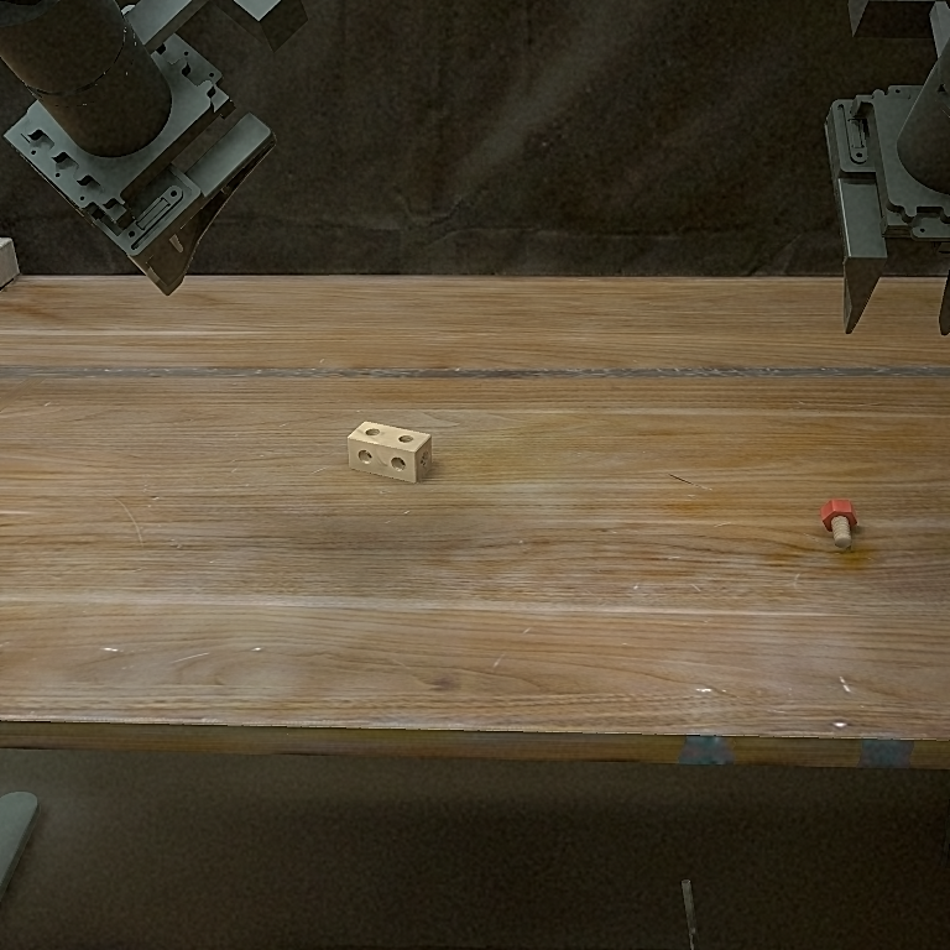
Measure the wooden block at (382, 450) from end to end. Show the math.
Physical size ≈ 6.8 cm
Edges: (347, 443), (431, 460)
Size in pixels = √((431 − 347)² + (460 − 443)²) = 86 px
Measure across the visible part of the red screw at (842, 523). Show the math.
Physical size ≈ 3.6 cm
Edges: (830, 499), (852, 542)
Size in pixels = √((852 − 830)² + (542 − 499)²) = 48 px
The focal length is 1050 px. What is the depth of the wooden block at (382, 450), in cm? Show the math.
Distance = focal length × physical size / size in pixels = 1050 × 6.8 / 86 = 83.0 cm
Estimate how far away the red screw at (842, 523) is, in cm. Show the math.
Distance = focal length × physical size / size in pixels = 1050 × 3.6 / 48 = 78.8 cm
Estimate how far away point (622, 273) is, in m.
1.243
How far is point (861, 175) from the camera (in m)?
0.568
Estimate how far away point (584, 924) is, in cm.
147.5
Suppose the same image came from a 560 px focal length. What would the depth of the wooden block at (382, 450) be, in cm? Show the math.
Distance = focal length × physical size / size in pixels = 560 × 6.8 / 86 = 44.3 cm
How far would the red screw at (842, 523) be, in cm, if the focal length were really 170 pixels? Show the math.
Distance = focal length × physical size / size in pixels = 170 × 3.6 / 48 = 12.8 cm
